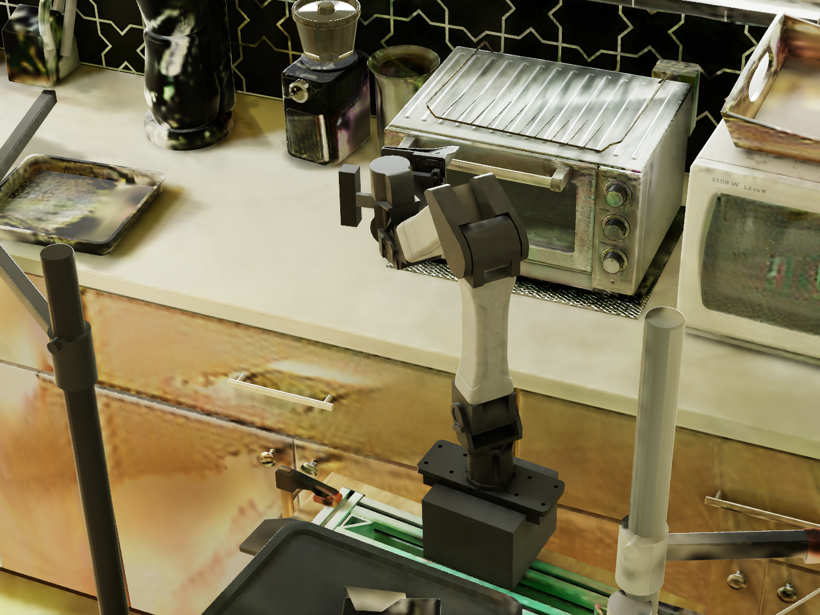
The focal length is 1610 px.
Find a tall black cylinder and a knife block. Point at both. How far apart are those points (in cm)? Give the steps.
Tall black cylinder: at (195, 110), depth ≈ 296.8 cm
Knife block: at (33, 43), depth ≈ 317.5 cm
Gap across the image ≈ 37.9 cm
Depth gap = 317.5 − 296.8 = 20.7 cm
Distance = √(gap across the image² + depth gap²) = √(37.9² + 20.7²) = 43.2 cm
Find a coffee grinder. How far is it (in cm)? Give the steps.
Pixel: (325, 66)
Opposite edges: (281, 84), (368, 80)
Size in pixels = √((368 − 281)² + (84 − 80)²) = 87 px
True size ≈ 16.7 cm
Depth = focal length × true size ÷ size in pixels = 1610 × 16.7 ÷ 87 = 309.0 cm
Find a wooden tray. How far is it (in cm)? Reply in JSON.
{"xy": [795, 77], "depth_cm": 251.5}
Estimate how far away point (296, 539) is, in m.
2.085
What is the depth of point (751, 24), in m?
2.681
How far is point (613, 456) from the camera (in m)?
2.457
